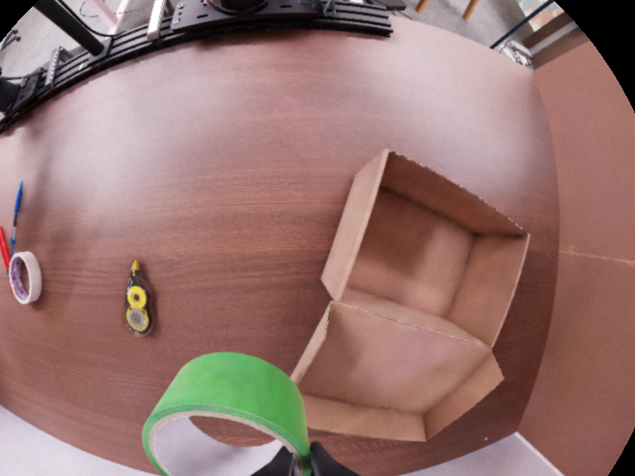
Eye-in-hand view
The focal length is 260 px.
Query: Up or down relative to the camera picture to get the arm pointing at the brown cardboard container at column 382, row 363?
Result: up
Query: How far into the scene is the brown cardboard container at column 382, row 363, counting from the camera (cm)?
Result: 22.9cm
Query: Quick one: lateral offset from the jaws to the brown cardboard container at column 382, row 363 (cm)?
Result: 8.1cm to the right
